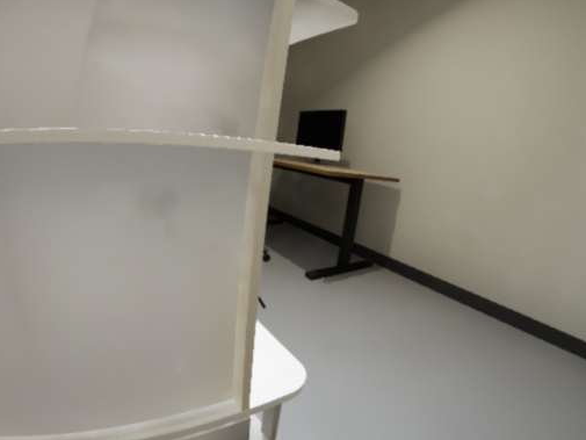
From the viewpoint of this photo, point <284, 413> is 83.4 cm away.
Measured from the camera, the farther of point <77, 341> and point <309, 167> is point <309, 167>.
From where the picture was taken, point <95, 230> is about 16.3 cm away.
Point <272, 338> is at a depth of 40.1 cm.
In camera coordinates, point <183, 314> has a depth of 21.8 cm.
